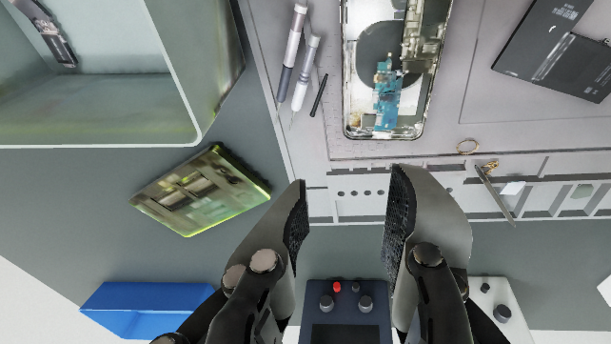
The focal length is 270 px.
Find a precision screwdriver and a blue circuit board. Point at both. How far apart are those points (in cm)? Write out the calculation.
Precision screwdriver: at (298, 101), depth: about 21.3 cm
Blue circuit board: at (387, 105), depth: about 21.6 cm
Difference across the image: about 7.1 cm
Depth difference = 21.6 - 21.3 = 0.3 cm
Distance = sqrt(difference across the image^2 + depth difference^2) = sqrt(7.1^2 + 0.3^2) = 7.1 cm
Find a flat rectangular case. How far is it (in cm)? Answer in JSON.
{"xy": [196, 194], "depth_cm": 28.6}
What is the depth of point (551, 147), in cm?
24.6
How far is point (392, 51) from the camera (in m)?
0.194
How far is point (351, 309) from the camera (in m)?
0.383
